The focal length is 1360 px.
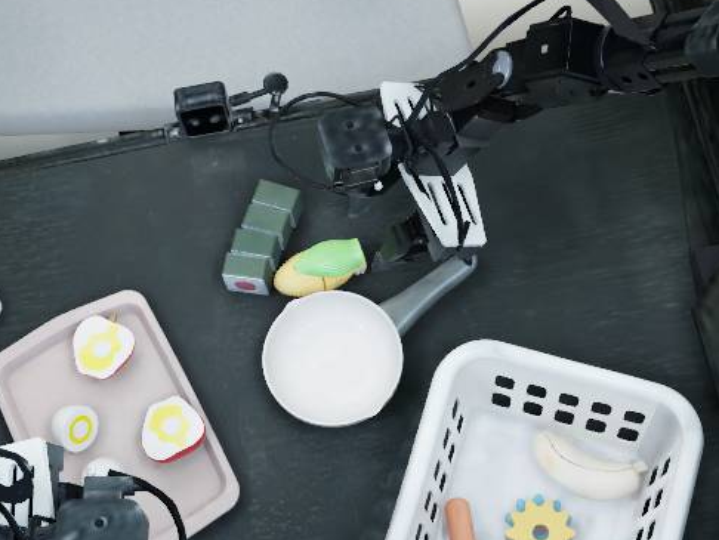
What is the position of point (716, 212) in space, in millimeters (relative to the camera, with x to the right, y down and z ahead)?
(306, -49, 1176)

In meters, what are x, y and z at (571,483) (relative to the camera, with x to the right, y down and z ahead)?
(0.165, 0.165, 1.061)

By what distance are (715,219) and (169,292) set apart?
47.3 cm

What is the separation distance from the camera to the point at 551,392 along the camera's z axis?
1044 mm

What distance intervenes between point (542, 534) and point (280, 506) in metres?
0.211

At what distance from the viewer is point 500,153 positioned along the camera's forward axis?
1.209m

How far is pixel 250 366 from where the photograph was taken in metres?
1.149

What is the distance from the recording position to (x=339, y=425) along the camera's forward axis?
1.094 meters

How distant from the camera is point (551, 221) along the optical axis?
3.877 ft

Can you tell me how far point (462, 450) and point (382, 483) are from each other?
0.230 feet

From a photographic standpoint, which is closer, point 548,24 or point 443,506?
point 548,24

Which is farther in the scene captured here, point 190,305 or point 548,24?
point 190,305

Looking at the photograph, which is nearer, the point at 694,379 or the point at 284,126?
the point at 694,379

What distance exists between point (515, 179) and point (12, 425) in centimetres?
47.9

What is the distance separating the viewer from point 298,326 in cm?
115.1

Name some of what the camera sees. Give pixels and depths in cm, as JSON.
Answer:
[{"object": "toy apple", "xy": [167, 438], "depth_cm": 110.2}, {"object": "toy banana", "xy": [613, 486], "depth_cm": 105.5}, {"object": "pan", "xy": [333, 367], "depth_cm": 114.2}]

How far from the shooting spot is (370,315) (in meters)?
1.146

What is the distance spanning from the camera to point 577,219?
3.873ft
